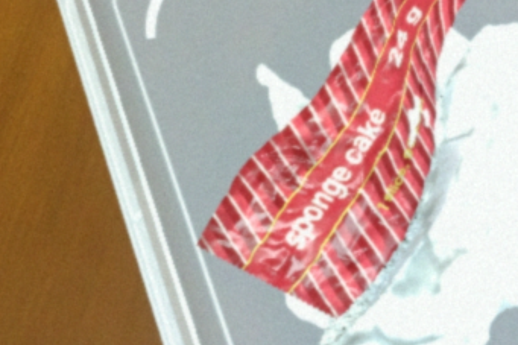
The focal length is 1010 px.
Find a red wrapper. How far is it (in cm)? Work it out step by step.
Location: (286, 231)
Edge pixels: (311, 100), (423, 184)
Size in the image = sqrt((423 - 311)**2 + (184 - 100)**2) = 140 px
Real size ~ 4.6 cm
Distance from the camera = focal length * real size / size in the image = 1010 * 4.6 / 140 = 33.2 cm
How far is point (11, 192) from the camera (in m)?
0.37
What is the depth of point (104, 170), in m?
0.37
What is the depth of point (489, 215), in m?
0.31
